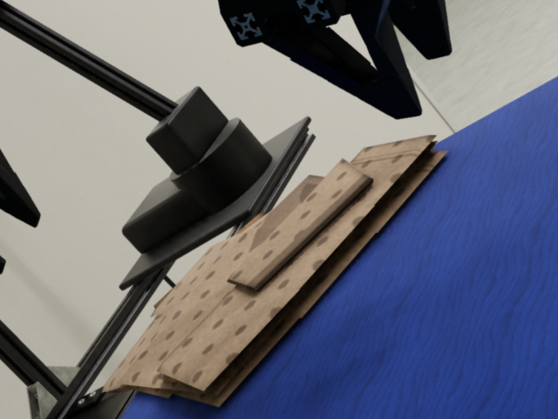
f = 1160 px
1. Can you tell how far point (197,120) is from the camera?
1.28 m
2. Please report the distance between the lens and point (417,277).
0.59 m
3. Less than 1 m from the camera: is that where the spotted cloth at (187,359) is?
yep
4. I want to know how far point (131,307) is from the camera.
1.28 m
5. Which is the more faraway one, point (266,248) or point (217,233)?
point (217,233)
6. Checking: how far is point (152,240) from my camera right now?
1.33 m
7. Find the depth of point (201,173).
1.25 m
